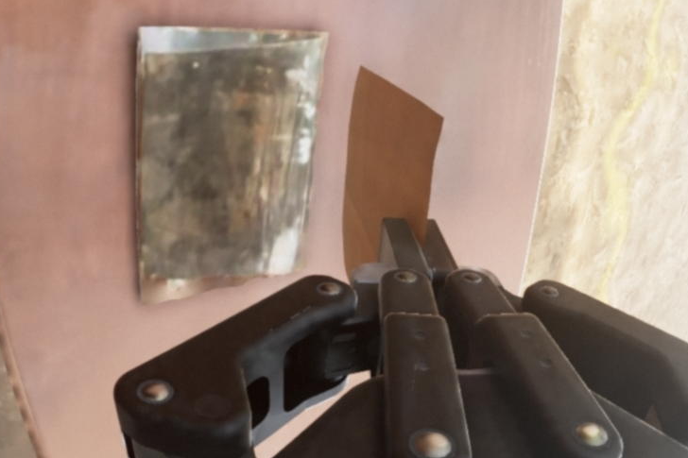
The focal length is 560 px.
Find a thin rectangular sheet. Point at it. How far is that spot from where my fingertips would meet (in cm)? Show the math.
Where the fingertips would meet: at (405, 246), depth ≈ 17.5 cm
Thin rectangular sheet: at (191, 164), depth ≈ 24.9 cm
Ahead = object depth - fingertip depth = 24.9 - 17.5 = 7.4 cm
Right of the fingertips ≈ -8.3 cm
Down from the fingertips ≈ -3.2 cm
Distance = √(ahead² + right² + down²) = √(7.4² + (-8.3)² + (-3.2)²) = 11.6 cm
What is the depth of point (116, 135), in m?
0.23
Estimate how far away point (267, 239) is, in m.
0.29
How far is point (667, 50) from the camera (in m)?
1.54
